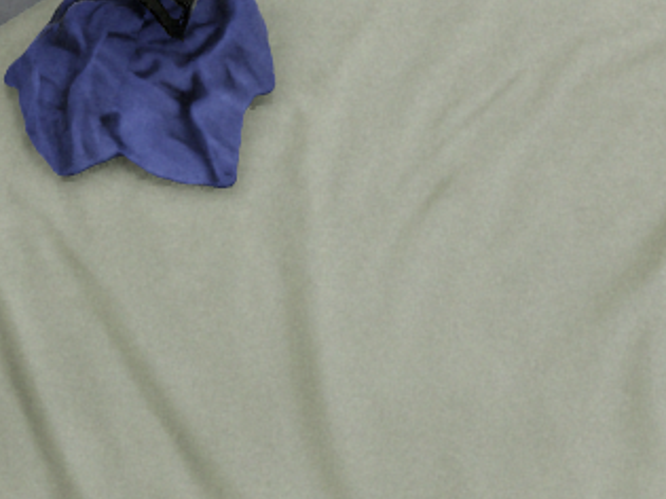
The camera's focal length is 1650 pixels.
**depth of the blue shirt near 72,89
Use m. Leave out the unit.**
1.46

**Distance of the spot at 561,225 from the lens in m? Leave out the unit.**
1.42

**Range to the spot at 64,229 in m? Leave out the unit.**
1.44

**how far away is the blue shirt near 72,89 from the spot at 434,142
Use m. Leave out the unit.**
0.32

